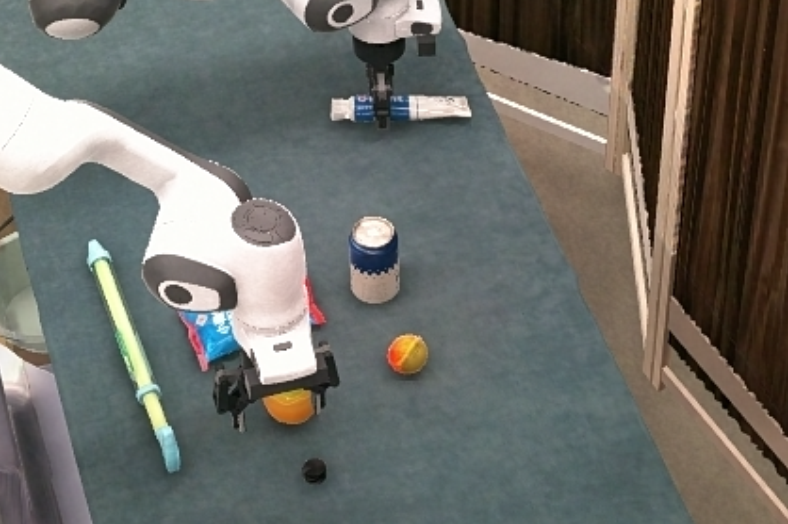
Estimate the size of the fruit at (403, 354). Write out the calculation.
Real size ≈ 5.2 cm
Endpoints: (388, 354), (427, 354)
Size in the image = 427 - 388 = 39 px
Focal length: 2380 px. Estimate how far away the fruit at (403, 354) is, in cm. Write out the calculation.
Distance = focal length * real size / size in the image = 2380 * 5.2 / 39 = 317.3 cm
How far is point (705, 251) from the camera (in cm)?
368.5
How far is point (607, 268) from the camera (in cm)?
422.3
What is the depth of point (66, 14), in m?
2.953
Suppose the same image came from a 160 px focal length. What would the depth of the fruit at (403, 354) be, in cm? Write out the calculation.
Distance = focal length * real size / size in the image = 160 * 5.2 / 39 = 21.3 cm
